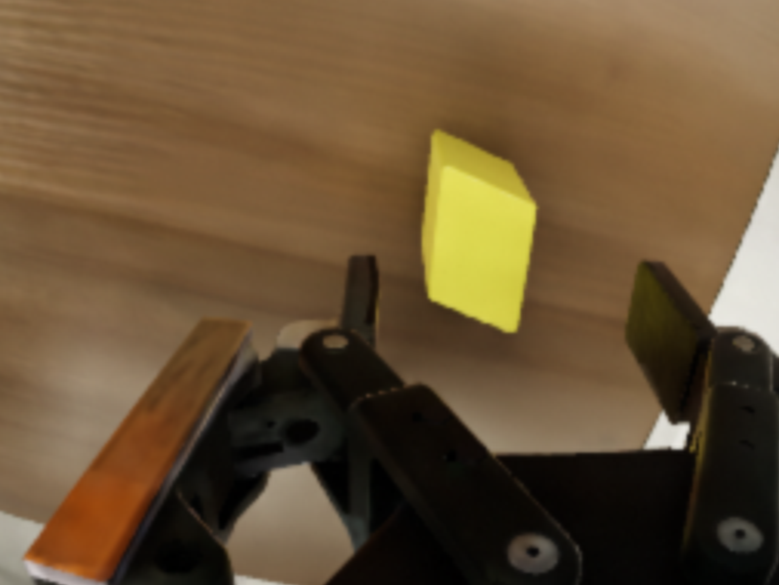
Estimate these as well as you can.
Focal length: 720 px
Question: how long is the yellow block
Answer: 51 mm

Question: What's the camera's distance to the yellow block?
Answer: 185 mm

